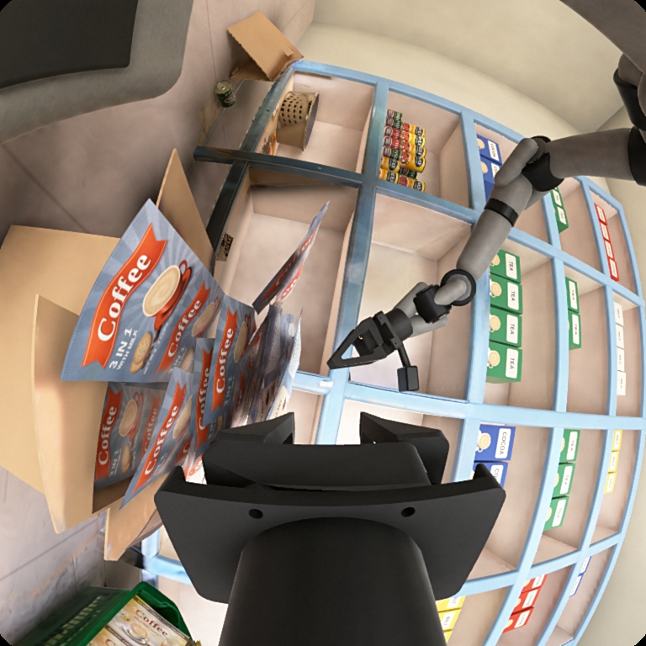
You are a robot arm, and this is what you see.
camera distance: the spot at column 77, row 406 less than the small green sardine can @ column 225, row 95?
Yes

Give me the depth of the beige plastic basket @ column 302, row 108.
905 millimetres, roughly.

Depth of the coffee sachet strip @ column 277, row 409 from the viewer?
Depth: 246 millimetres.

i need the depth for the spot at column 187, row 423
I'd estimate 292 millimetres.

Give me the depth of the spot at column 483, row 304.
Approximately 746 millimetres.

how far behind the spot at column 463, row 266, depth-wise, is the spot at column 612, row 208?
Something like 567 millimetres.

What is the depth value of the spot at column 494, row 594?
Maybe 649 millimetres.

